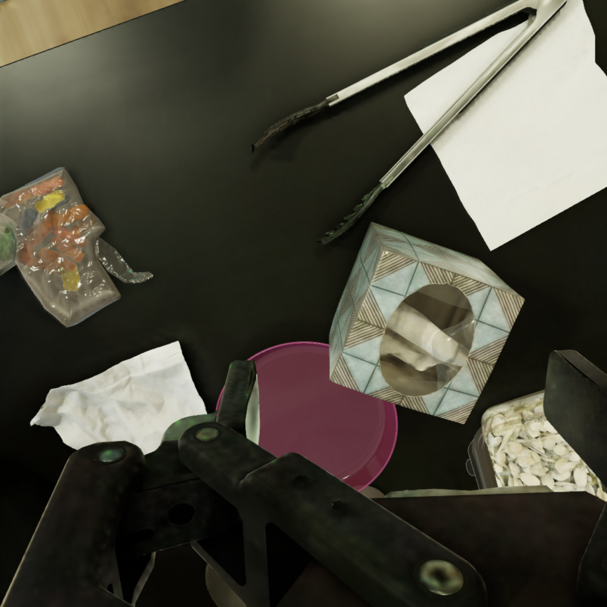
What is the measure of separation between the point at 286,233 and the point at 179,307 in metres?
0.133

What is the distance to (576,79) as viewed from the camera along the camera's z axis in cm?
47.5

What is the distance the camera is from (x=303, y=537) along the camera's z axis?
8.3 cm

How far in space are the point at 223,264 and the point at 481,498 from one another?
45.9 centimetres

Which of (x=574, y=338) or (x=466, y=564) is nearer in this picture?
(x=466, y=564)

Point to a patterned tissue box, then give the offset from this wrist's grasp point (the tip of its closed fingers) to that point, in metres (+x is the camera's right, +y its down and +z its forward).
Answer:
(403,271), offset (0.044, -0.043, 0.223)

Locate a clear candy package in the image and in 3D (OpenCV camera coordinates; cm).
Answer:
(63,221), at (-22.4, -7.7, 51.1)

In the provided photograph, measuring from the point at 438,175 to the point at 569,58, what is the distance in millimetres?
143

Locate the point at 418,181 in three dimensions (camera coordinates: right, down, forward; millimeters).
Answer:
(106, -113, 506)

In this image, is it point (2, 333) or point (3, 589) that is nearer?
point (3, 589)

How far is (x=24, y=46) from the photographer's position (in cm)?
116.9

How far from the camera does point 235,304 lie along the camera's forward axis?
0.547 meters

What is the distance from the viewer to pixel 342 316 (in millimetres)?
456

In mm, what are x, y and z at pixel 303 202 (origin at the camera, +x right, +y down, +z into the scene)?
(0, -95, 516)

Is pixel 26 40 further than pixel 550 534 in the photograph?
Yes

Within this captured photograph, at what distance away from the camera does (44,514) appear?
91 millimetres

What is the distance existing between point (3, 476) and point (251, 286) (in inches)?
13.28

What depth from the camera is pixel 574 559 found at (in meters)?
0.082

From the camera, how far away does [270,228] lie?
524mm
